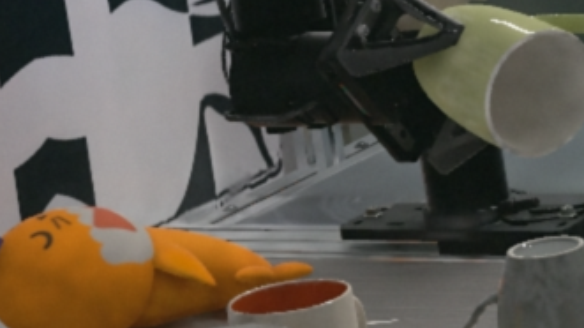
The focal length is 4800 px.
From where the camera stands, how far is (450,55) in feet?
9.78

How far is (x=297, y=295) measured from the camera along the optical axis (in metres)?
3.24

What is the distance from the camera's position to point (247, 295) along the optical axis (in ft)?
10.60

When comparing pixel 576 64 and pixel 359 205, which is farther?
pixel 359 205

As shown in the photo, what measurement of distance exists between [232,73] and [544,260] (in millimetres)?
238

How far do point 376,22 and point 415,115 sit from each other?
76 mm

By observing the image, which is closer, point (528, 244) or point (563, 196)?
point (528, 244)

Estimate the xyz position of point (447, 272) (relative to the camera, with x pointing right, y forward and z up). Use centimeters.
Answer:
(11.4, 353.0, -8.0)

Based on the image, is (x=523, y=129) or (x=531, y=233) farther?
(x=531, y=233)

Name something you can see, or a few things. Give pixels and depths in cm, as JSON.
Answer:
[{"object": "light green mug", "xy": [523, 113], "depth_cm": 302.4}, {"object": "orange plush toy", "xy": [104, 281], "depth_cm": 344.1}]

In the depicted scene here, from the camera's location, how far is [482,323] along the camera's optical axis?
3.38 m

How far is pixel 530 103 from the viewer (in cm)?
302.6

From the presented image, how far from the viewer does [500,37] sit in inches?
116.41

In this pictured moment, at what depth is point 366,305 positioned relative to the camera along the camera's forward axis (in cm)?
347.4

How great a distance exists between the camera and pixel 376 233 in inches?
142.17

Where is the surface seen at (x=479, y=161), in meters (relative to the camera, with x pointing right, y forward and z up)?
(0.139, 3.563, 0.002)

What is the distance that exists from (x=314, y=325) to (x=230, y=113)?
0.505 ft

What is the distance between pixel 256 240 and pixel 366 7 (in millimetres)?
727
